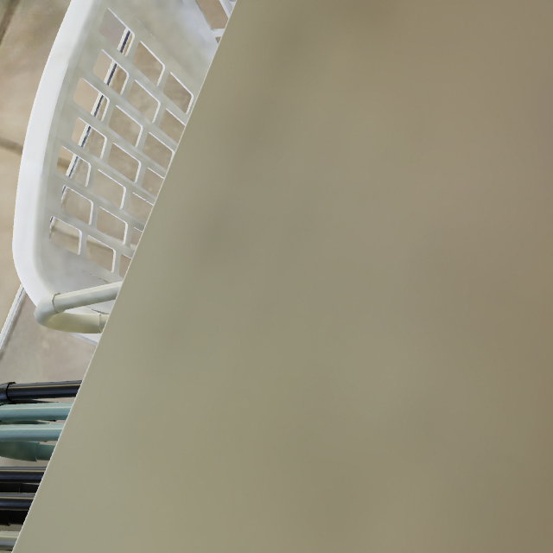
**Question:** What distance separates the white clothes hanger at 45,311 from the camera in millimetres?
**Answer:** Its depth is about 1092 millimetres.

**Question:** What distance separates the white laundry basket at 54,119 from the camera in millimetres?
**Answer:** Its depth is about 1995 millimetres.

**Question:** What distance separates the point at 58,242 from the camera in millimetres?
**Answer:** Its depth is about 2246 millimetres.

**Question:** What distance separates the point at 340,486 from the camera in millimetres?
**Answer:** Its depth is about 819 millimetres.

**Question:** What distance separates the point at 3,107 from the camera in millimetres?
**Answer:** Its depth is about 2728 millimetres.

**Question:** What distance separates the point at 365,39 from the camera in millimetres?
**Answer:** Its depth is about 859 millimetres.

